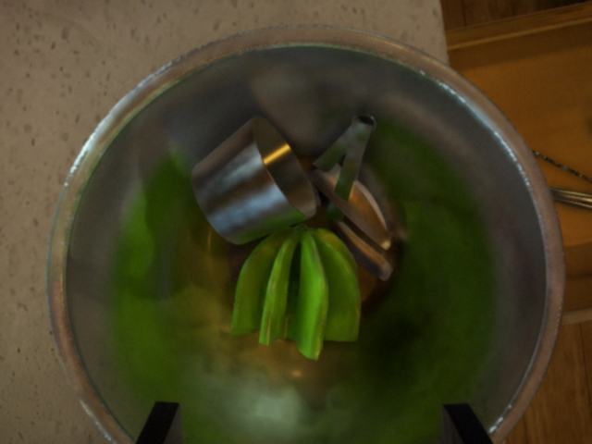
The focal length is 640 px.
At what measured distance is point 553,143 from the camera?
2.028 feet

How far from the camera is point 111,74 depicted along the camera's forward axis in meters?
0.305

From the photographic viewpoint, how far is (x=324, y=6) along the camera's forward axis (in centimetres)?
30.0

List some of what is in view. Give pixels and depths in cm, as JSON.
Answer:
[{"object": "small steel measuring cup", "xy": [237, 182], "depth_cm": 25.9}, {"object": "metal kitchen utensil", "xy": [328, 173], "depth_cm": 30.3}, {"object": "bar spoon", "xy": [585, 178], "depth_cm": 62.0}]

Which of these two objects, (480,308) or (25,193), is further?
(25,193)

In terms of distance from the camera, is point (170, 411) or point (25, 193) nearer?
point (170, 411)

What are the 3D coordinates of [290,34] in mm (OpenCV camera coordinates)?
(-2, -66, 226)

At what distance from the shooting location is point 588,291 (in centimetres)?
59.3

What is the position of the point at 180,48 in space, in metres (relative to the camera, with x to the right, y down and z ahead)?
(-0.055, -0.082, 0.303)

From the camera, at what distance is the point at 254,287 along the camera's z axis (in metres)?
0.283

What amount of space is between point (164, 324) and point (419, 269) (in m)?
0.126

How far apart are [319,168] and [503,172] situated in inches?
3.42

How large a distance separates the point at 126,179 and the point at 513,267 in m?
0.166

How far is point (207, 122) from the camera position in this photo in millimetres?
280

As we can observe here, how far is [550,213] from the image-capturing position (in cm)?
23.8

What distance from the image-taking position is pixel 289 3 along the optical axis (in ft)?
0.983

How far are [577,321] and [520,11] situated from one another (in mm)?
798

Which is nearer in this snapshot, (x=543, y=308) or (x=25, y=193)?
(x=543, y=308)
